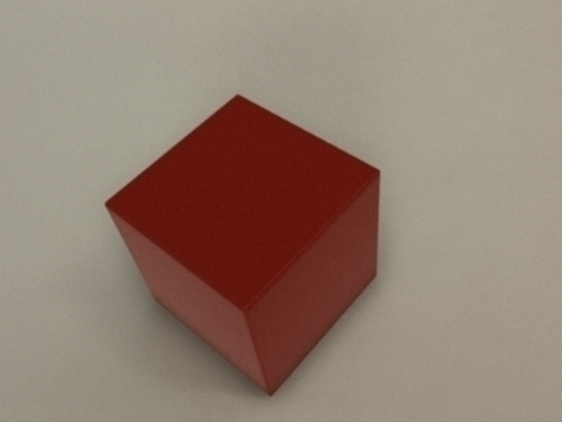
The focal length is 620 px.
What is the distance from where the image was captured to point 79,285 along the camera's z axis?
189 millimetres

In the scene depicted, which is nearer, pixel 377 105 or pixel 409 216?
pixel 409 216

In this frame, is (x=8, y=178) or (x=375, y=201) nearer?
(x=375, y=201)

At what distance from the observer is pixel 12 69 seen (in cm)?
25.9

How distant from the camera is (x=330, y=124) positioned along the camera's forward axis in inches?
8.70

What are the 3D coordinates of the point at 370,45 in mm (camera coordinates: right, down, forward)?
(36, -66, 246)

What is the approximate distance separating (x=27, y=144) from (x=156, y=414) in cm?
12.1

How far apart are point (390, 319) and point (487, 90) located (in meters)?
0.10

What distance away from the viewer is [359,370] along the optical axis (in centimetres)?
16.4

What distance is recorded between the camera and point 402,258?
0.603 ft

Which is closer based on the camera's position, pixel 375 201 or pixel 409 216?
pixel 375 201

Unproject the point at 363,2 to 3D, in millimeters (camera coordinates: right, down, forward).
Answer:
(35, -90, 264)

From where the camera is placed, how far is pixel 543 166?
0.656ft

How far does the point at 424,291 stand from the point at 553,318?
0.113 feet

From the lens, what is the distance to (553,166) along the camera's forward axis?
0.20 metres

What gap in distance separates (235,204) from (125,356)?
2.44 inches

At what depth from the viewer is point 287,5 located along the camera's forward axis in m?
0.27

